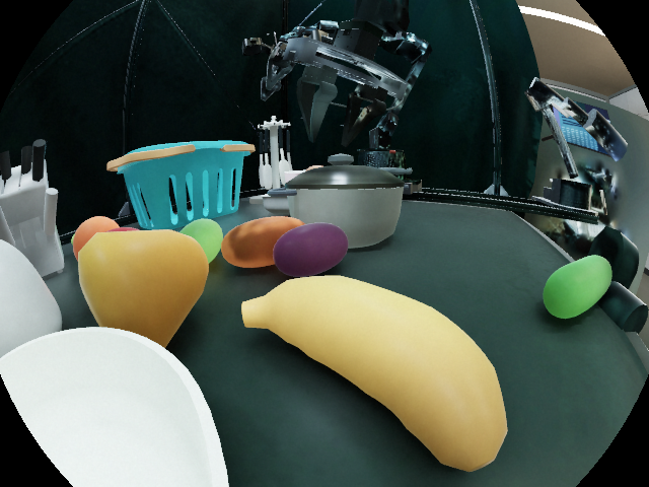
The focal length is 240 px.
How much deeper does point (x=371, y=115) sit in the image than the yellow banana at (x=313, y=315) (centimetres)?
18.5 cm.

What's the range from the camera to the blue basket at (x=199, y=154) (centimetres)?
32.7 cm.

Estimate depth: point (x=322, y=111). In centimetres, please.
22.5 cm.

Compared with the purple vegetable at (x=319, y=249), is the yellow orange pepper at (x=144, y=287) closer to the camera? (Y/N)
Y.

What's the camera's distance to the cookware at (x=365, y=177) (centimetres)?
18.6 cm.

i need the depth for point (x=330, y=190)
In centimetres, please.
18.1 cm.

